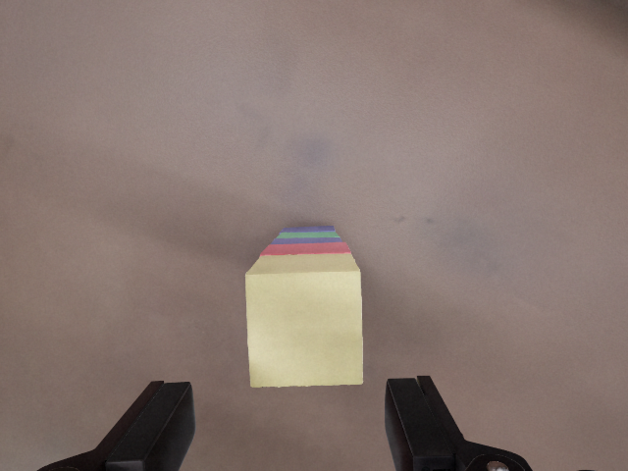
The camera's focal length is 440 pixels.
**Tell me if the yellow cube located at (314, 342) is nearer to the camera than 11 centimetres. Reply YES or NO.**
NO.

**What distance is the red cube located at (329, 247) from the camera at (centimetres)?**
30.5

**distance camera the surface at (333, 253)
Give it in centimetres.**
28.0

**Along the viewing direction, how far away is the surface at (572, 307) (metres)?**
0.520

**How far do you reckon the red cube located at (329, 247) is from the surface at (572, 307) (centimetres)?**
37.5

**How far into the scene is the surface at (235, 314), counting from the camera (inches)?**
20.6

